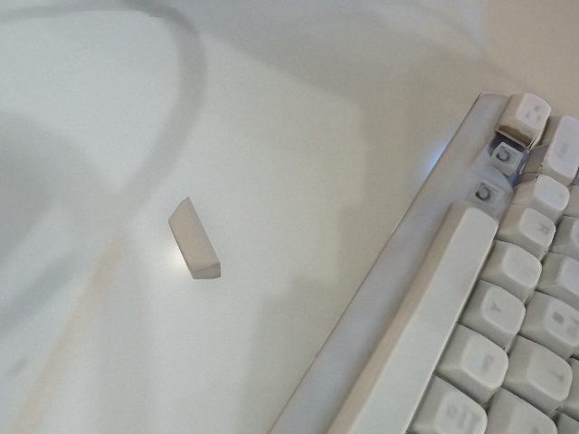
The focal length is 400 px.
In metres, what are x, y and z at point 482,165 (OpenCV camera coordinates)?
(0.082, -0.022, 0.170)

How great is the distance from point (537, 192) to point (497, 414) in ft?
0.275

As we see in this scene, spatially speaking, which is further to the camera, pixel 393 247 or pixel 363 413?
pixel 393 247

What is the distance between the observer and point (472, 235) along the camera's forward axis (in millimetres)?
139

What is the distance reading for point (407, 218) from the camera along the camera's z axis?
0.157 m

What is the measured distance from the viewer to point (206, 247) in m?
0.118

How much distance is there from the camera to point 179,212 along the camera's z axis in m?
0.122

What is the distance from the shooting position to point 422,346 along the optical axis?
0.388 feet

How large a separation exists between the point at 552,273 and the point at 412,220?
0.164 ft

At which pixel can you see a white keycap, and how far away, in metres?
[194,256], 0.118 metres

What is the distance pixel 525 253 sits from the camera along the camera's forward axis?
139 mm

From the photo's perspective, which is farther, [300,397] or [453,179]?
[453,179]

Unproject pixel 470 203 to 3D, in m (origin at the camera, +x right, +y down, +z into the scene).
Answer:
(0.066, -0.005, 0.146)

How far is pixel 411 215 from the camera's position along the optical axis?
0.516ft

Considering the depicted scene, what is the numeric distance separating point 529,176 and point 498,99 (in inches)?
2.05

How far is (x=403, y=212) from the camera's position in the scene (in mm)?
159

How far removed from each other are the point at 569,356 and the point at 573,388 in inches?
0.51
